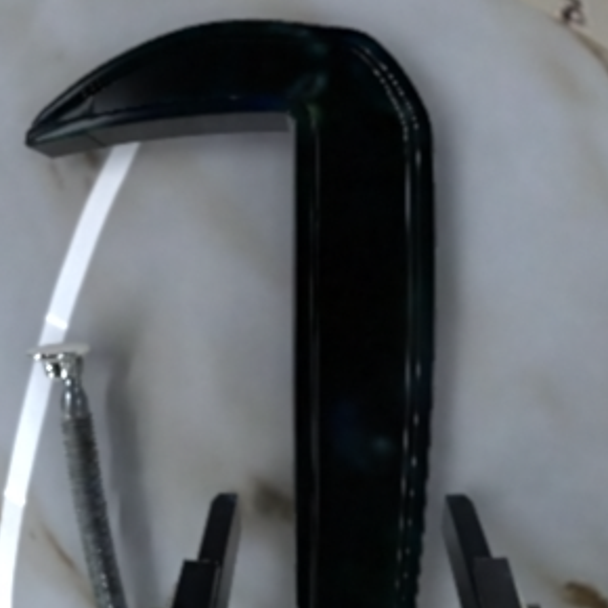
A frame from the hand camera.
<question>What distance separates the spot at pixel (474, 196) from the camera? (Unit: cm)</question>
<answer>roughly 16.8 centimeters</answer>
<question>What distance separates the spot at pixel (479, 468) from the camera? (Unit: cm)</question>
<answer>roughly 16.8 centimeters</answer>
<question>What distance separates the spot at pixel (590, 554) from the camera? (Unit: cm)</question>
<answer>roughly 16.3 centimeters</answer>
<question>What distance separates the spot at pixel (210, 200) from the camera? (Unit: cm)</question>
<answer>roughly 17.4 centimeters</answer>
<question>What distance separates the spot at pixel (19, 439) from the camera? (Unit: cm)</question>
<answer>roughly 18.0 centimeters</answer>
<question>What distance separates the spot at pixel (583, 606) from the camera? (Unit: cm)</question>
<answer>roughly 16.3 centimeters</answer>
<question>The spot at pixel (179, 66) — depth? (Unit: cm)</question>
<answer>roughly 15.8 centimeters</answer>
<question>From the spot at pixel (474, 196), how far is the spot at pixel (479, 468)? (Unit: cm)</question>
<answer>roughly 10.0 centimeters</answer>
